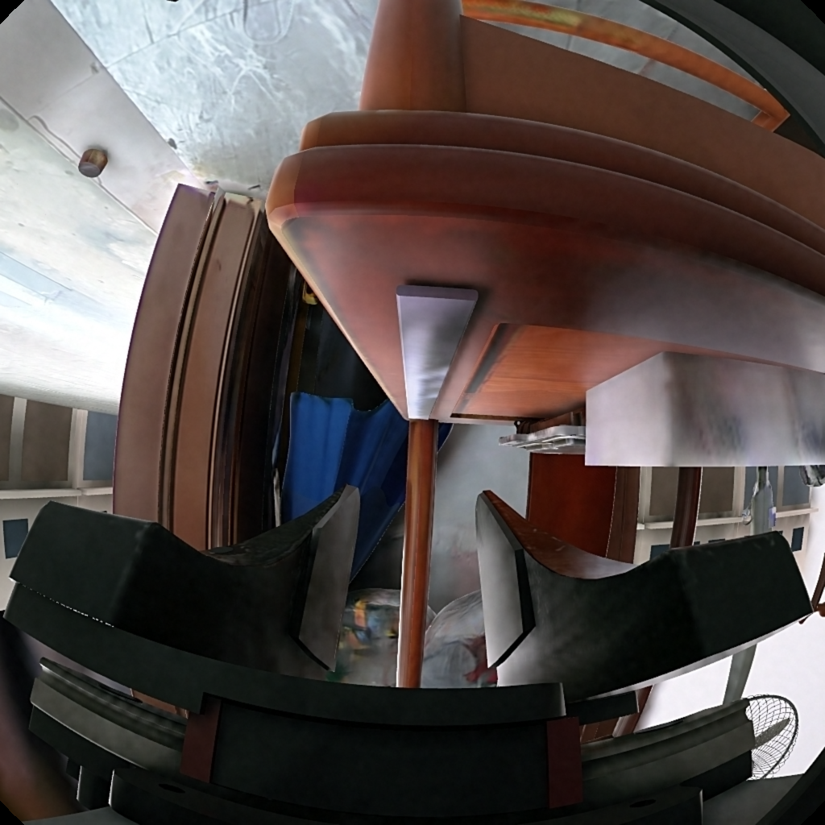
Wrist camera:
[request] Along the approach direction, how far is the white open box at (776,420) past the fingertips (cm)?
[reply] 1.4 cm
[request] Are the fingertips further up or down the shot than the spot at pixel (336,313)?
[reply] down
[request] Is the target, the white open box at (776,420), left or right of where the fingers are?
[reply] right
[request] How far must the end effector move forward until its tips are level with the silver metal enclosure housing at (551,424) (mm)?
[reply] 134 mm
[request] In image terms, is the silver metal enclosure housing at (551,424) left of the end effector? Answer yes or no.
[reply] no
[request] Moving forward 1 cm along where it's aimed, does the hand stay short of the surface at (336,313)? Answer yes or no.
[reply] yes
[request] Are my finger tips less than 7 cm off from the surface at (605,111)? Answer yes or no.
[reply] no
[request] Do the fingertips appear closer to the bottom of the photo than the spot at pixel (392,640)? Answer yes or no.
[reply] no
